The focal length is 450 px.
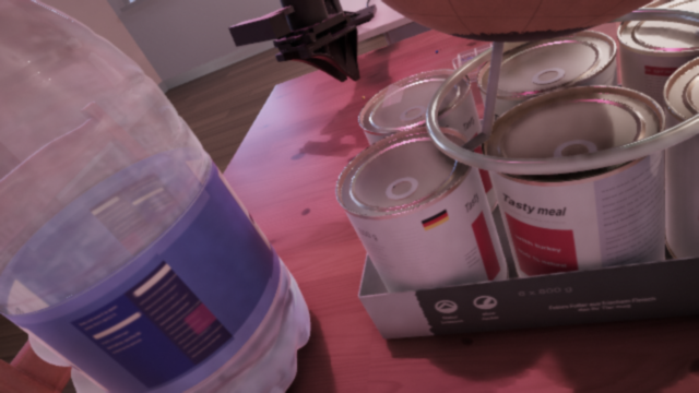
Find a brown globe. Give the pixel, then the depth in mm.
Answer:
(531,22), 202 mm

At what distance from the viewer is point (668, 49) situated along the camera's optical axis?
11.48 inches

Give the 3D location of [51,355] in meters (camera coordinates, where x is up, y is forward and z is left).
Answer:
(-0.128, 0.360, 0.239)

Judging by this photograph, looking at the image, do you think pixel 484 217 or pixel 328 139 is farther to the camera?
pixel 328 139

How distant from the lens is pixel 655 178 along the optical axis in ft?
0.794

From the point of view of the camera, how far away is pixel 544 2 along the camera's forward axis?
18.6cm

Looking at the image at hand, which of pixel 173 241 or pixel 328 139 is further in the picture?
pixel 328 139

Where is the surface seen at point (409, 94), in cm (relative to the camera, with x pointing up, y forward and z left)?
(9.0, 39.6, -5.3)

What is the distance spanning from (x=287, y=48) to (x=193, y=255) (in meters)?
0.420

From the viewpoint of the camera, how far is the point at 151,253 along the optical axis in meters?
0.245

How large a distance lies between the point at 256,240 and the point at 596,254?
21.8 cm

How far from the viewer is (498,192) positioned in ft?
0.921

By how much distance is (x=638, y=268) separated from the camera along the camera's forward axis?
25.6 centimetres

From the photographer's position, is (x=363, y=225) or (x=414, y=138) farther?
(x=414, y=138)

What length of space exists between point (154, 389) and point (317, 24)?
474mm

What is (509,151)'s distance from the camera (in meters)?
0.277

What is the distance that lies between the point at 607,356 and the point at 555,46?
0.763ft

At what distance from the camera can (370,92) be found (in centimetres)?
73.3
